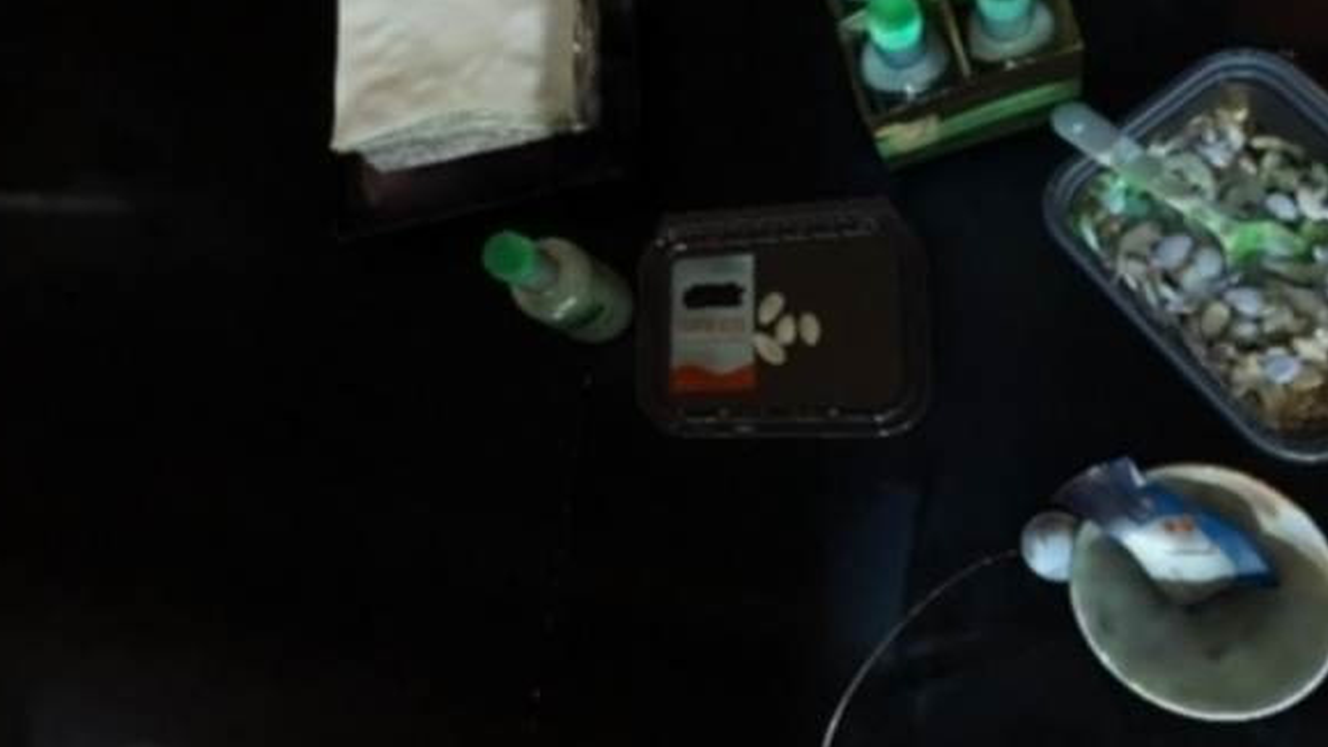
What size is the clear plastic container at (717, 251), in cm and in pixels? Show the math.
Actual span ≈ 17.4 cm
Edges: (636, 316), (929, 316)
Apparent span = 929 − 636 = 293 px
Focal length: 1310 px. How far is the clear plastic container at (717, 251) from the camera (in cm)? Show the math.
Distance from the camera = focal length × actual span / apparent span = 1310 × 17.4 / 293 = 77.8 cm
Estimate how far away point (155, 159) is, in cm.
100.8
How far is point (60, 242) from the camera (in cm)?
102.4
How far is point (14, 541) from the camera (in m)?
0.971
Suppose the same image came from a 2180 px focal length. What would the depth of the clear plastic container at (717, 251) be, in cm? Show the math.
Distance from the camera = focal length × actual span / apparent span = 2180 × 17.4 / 293 = 129.5 cm
